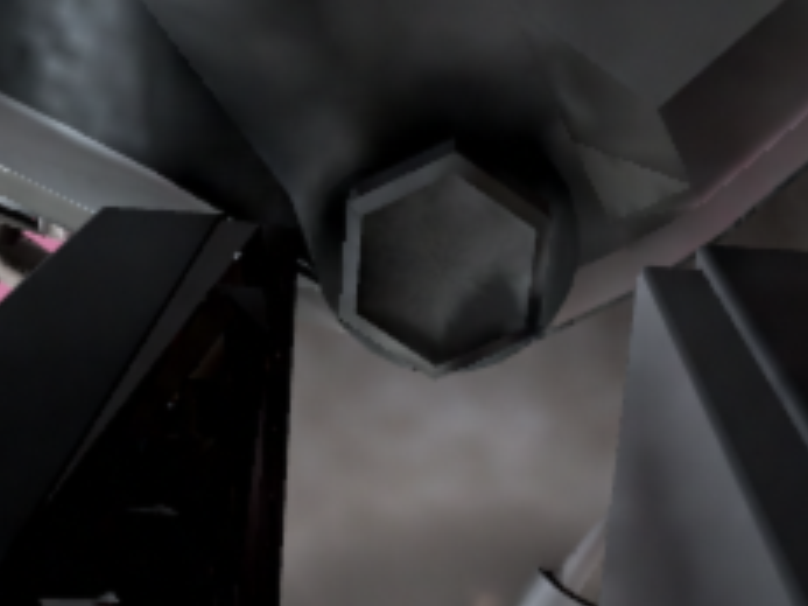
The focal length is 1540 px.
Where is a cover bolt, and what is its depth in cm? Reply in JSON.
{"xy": [390, 278], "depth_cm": 8.5}
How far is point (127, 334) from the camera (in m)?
0.059
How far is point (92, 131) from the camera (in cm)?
8.0
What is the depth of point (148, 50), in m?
0.081
